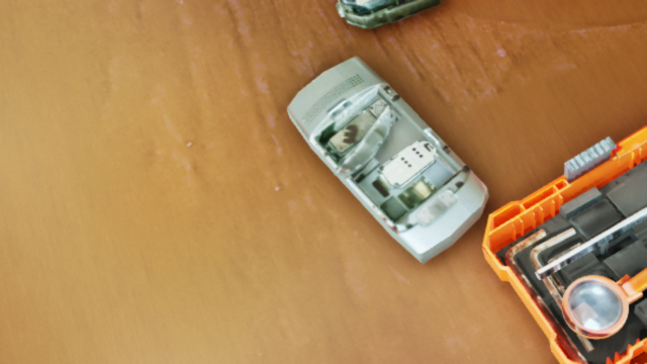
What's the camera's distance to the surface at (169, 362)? 52.7 cm
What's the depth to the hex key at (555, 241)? 51.0 cm
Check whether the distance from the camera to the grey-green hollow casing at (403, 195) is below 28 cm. no
